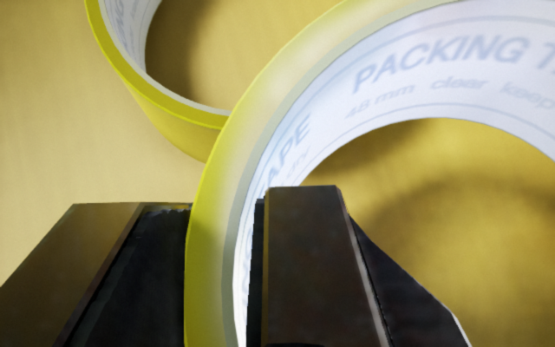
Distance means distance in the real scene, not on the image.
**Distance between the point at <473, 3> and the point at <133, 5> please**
approx 11.4 cm

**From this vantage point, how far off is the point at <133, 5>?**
Approximately 16.2 cm.

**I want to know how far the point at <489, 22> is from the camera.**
Estimated at 8.4 cm.

